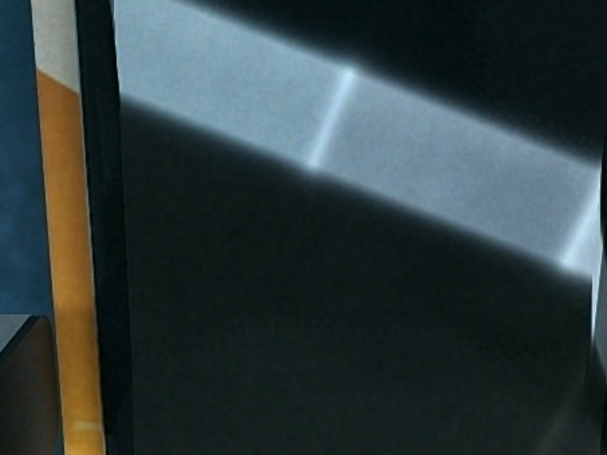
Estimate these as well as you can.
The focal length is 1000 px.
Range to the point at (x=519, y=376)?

Roughly 0.138 meters.

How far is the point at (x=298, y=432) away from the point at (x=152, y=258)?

Roughly 0.032 meters.

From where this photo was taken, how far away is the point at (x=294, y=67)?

Roughly 0.127 meters.

